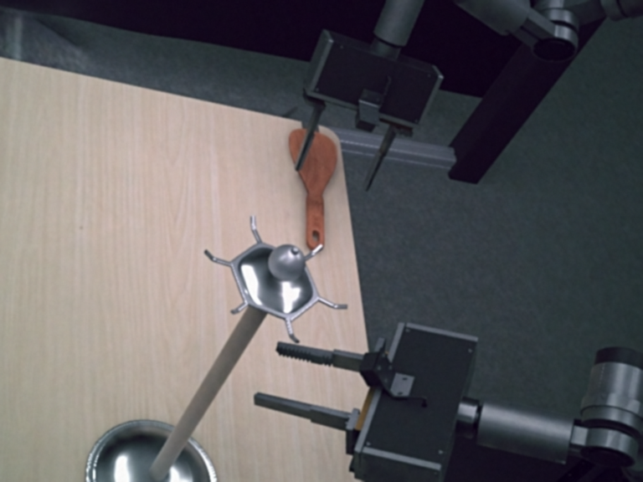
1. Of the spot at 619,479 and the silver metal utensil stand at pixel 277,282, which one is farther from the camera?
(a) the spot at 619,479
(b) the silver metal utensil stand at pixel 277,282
(a)
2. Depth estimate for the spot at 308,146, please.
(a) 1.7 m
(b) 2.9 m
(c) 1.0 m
(a)
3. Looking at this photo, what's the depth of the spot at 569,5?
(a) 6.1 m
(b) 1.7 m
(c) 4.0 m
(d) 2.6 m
(b)
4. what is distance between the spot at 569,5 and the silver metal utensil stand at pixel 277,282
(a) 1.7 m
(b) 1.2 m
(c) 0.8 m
(c)
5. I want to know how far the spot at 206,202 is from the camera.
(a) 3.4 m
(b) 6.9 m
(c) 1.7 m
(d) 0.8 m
(c)
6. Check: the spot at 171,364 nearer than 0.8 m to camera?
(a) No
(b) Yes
(a)
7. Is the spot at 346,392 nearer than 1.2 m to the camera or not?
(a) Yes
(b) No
(b)
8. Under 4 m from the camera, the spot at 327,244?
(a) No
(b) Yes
(b)
